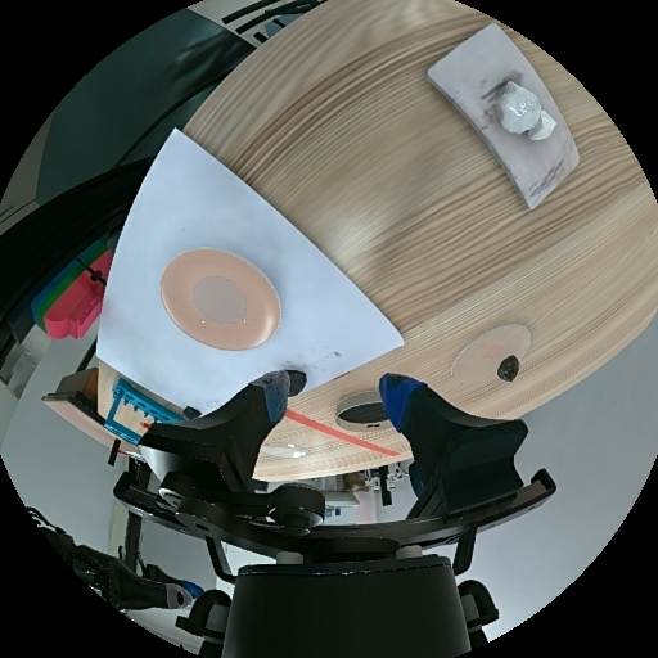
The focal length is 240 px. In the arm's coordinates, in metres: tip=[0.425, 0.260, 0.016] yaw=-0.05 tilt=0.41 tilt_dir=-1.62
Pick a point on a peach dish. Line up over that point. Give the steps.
Peach dish: at (211, 278)
Where the gripper would land: (333, 324)
Error right in the picture ≈ -0.079 m
Error up in the picture ≈ 0.043 m
Picture right, in the arm's axes = (cos(yaw), sin(yaw)) = (cos(-0.05), sin(-0.05)) = (0.999, -0.050)
Picture up, in the arm's axes = (-sin(yaw), cos(yaw)) = (0.050, 0.999)
Move = error right * picture right + error up * picture up = -0.079 * (0.999, -0.050) + 0.043 * (0.050, 0.999) = (-0.077, 0.047) m
New position = tip + move = (0.425, 0.260) + (-0.077, 0.047) = (0.348, 0.307) m
Length of the move = sqrt((-0.077)^2 + 0.047^2) = 0.090 m
Already lined up (within 0.02 m)? 0.090 >= 0.02, so no
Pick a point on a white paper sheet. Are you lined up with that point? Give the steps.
White paper sheet: at (176, 222)
Where the gripper would land: (333, 324)
Error right in the picture ≈ -0.092 m
Error up in the picture ≈ 0.084 m
Picture right, in the arm's axes = (cos(yaw), sin(yaw)) = (cos(-0.05), sin(-0.05)) = (0.999, -0.050)
Picture up, in the arm's axes = (-sin(yaw), cos(yaw)) = (0.050, 0.999)
Move = error right * picture right + error up * picture up = -0.092 * (0.999, -0.050) + 0.084 * (0.050, 0.999) = (-0.088, 0.089) m
New position = tip + move = (0.425, 0.260) + (-0.088, 0.089) = (0.337, 0.349) m
Length of the move = sqrt((-0.088)^2 + 0.089^2) = 0.125 m
Lined up (within 0.02 m)? 0.125 >= 0.02, so no
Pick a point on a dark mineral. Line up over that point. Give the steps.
Dark mineral: at (509, 365)
Where the gripper would land: (333, 324)
Error right in the picture ≈ 0.177 m
Error up in the picture ≈ -0.044 m
Picture right, in the arm's axes = (cos(yaw), sin(yaw)) = (cos(-0.05), sin(-0.05)) = (0.999, -0.050)
Picture up, in the arm's axes = (-sin(yaw), cos(yaw)) = (0.050, 0.999)
Move = error right * picture right + error up * picture up = 0.177 * (0.999, -0.050) + (-0.044) * (0.050, 0.999) = (0.175, -0.053) m
New position = tip + move = (0.425, 0.260) + (0.175, -0.053) = (0.600, 0.207) m
Length of the move = sqrt(0.175^2 + (-0.053)^2) = 0.183 m
Already lined up (within 0.02 m)? 0.183 >= 0.02, so no
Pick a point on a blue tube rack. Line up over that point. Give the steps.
Blue tube rack: at (124, 391)
Where the gripper would land: (333, 324)
Error right in the picture ≈ -0.294 m
Error up in the picture ≈ -0.117 m
Picture right, in the arm's axes = (cos(yaw), sin(yaw)) = (cos(-0.05), sin(-0.05)) = (0.999, -0.050)
Picture up, in the arm's axes = (-sin(yaw), cos(yaw)) = (0.050, 0.999)
Move = error right * picture right + error up * picture up = -0.294 * (0.999, -0.050) + (-0.117) * (0.050, 0.999) = (-0.300, -0.102) m
New position = tip + move = (0.425, 0.260) + (-0.300, -0.102) = (0.125, 0.158) m
Length of the move = sqrt((-0.300)^2 + (-0.102)^2) = 0.317 m
Already lined up (within 0.02 m)? 0.317 >= 0.02, so no
